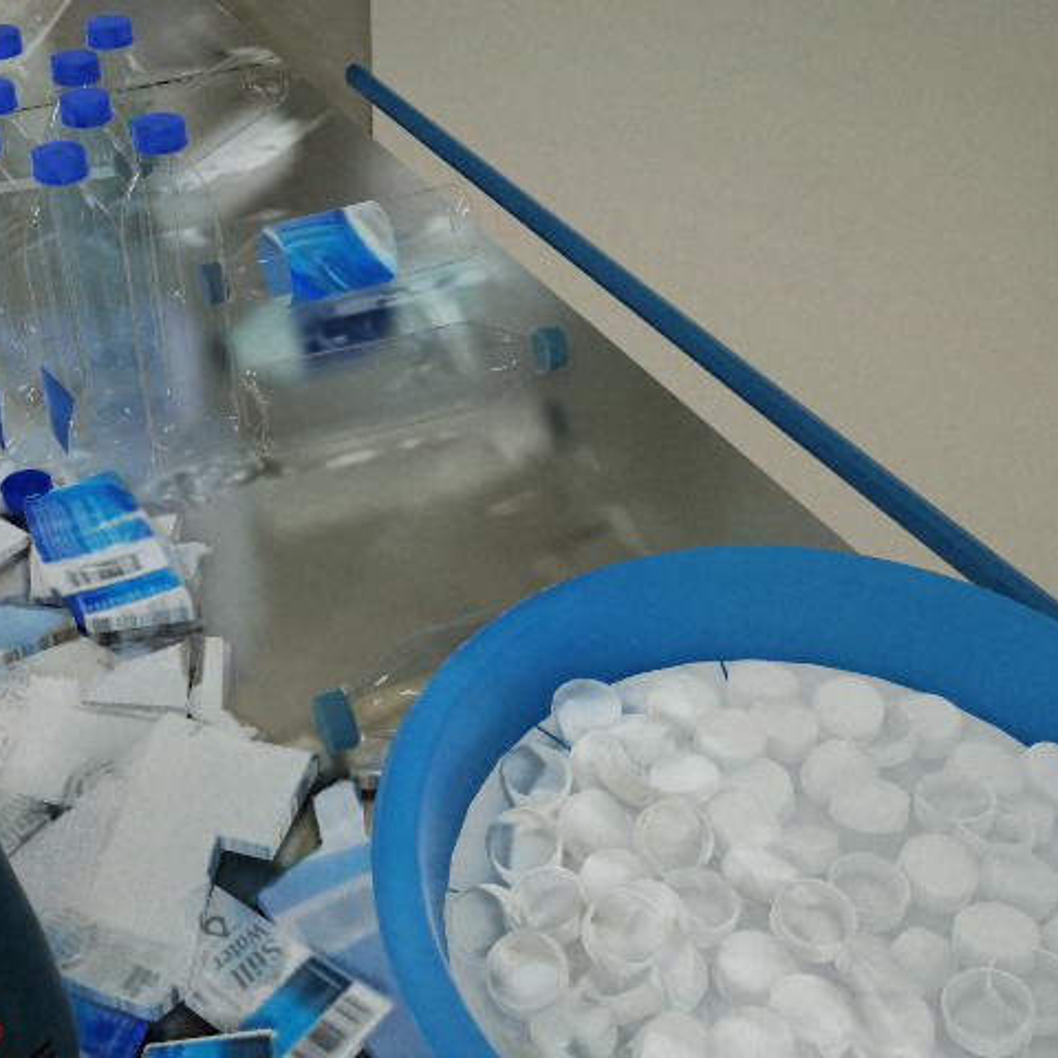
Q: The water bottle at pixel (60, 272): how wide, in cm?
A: 5
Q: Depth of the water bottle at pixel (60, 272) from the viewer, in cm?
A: 74
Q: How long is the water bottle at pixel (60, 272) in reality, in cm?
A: 20
